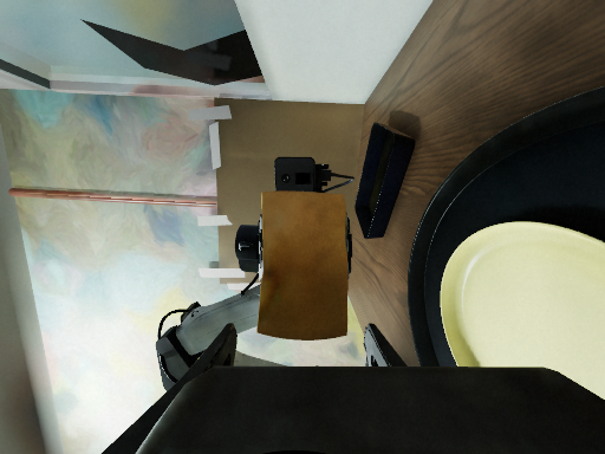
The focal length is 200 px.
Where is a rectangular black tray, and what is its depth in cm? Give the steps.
Location: (377, 212)
Endpoints: (361, 231), (395, 129)
Apparent size = √((395 − 361)² + (231 − 129)²) = 108 px
True size ≈ 27.6 cm
Depth = focal length × true size ÷ apparent size = 200 × 27.6 ÷ 108 = 51.1 cm
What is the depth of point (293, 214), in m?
0.128
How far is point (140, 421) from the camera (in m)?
0.062
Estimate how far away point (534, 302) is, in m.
0.173
